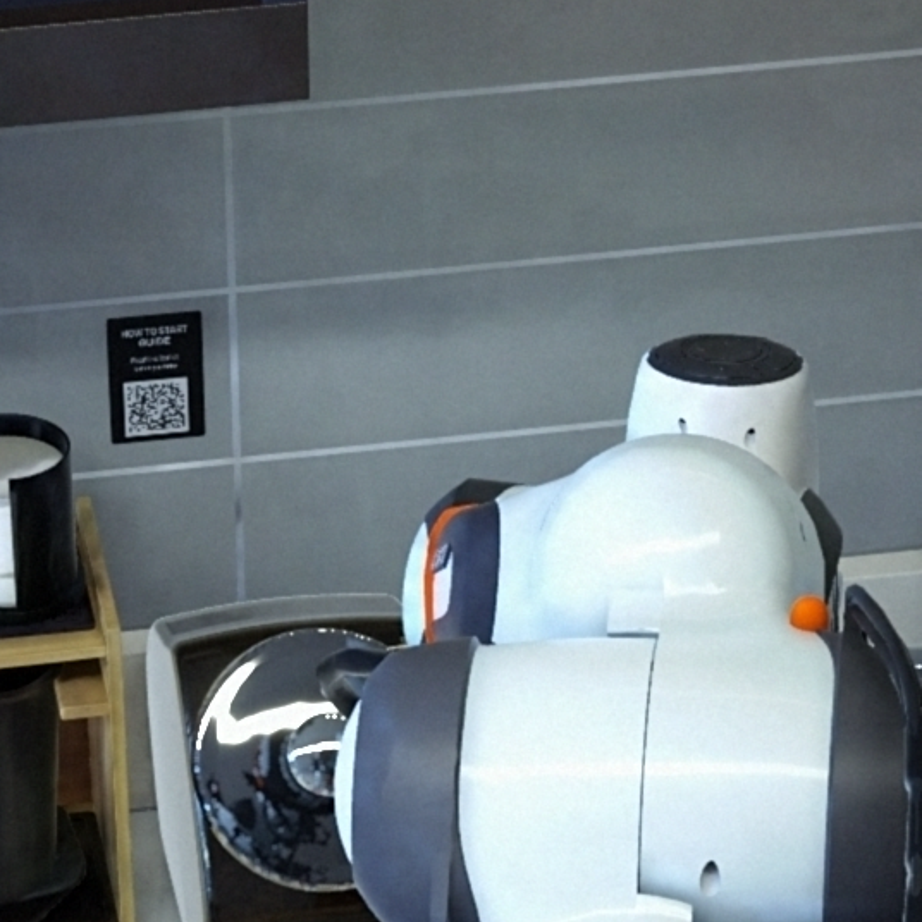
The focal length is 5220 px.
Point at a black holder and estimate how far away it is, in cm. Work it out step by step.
Location: (0, 544)
Edge pixels: (10, 413), (10, 627)
Apparent size = 627 - 413 = 214 px
Actual size ≈ 10.9 cm
Distance = focal length · actual size / apparent size = 5220 · 10.9 / 214 = 265.9 cm
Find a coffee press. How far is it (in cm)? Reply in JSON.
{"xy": [7, 819], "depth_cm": 266.2}
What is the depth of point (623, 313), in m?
2.716
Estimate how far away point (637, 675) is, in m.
1.796
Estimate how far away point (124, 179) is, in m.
2.629
